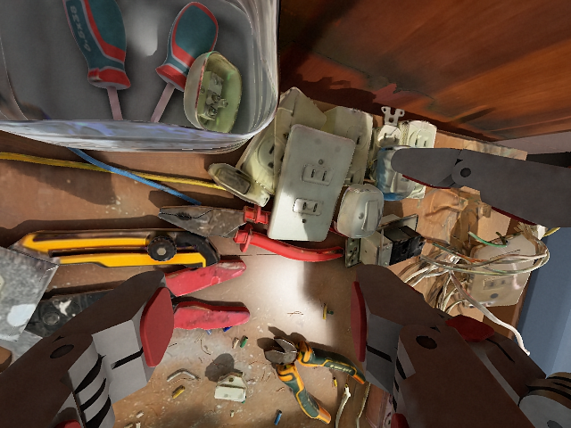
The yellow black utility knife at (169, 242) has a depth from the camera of 200 millimetres.
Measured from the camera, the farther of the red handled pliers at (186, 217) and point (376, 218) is point (376, 218).
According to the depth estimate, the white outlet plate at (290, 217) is 233 millimetres from the camera.
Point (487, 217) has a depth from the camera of 372 millimetres.
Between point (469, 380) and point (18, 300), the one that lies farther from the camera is point (18, 300).
